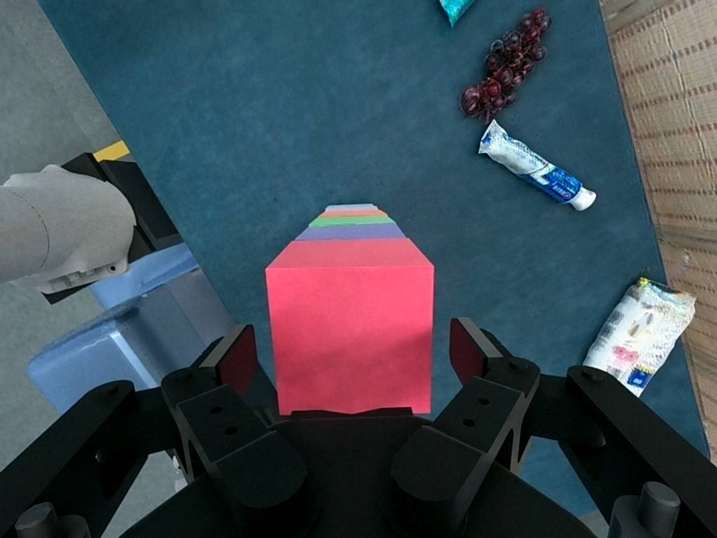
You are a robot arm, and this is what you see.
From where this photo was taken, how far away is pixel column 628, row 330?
54.8 centimetres

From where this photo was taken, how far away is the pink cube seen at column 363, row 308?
14.3 centimetres

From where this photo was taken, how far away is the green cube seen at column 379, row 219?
29.6 centimetres

